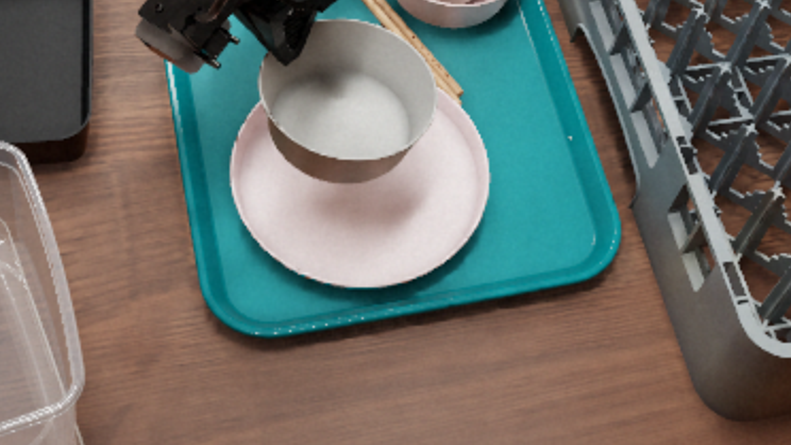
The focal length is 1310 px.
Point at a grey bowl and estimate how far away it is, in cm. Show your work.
Pixel: (383, 103)
Endpoints: (274, 143), (422, 55)
Apparent size = √((422 - 274)² + (143 - 55)²) = 172 px
True size ≈ 11.9 cm
Distance = focal length · true size / apparent size = 1310 · 11.9 / 172 = 90.6 cm
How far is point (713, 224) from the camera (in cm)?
85.9
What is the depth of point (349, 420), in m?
0.854
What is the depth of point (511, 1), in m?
1.072
